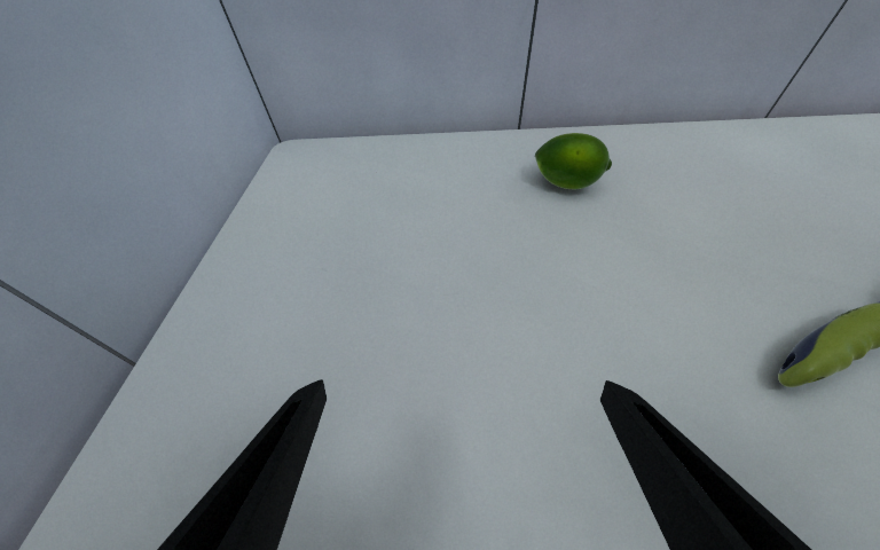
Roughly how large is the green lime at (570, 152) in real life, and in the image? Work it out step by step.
Actual span ≈ 6.7 cm
Endpoints: (564, 134), (582, 187)
Span in the image = sqrt((582 - 564)^2 + (187 - 134)^2) = 56 px
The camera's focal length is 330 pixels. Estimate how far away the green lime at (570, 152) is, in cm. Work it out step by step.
Depth = focal length * actual span / span in the image = 330 * 6.7 / 56 = 39.5 cm
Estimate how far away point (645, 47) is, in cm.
46.1
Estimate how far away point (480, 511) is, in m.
0.210
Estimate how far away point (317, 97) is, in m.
0.504
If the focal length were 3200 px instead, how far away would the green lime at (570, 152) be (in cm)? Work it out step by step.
Depth = focal length * actual span / span in the image = 3200 * 6.7 / 56 = 382.9 cm
